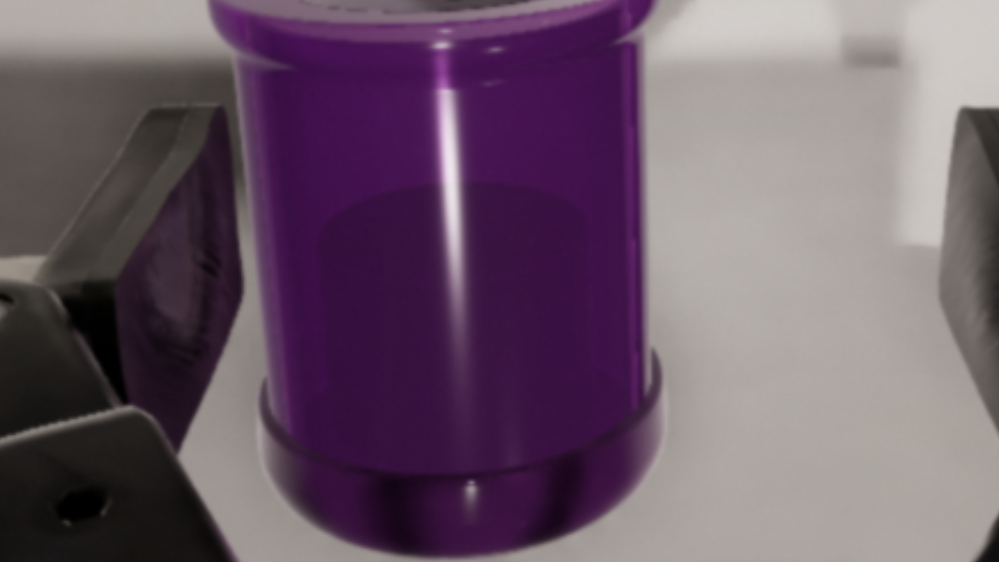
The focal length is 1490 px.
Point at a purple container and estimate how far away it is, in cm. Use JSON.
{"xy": [523, 192], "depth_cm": 14.0}
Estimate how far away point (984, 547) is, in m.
0.07
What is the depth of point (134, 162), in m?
0.13
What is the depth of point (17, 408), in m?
0.09
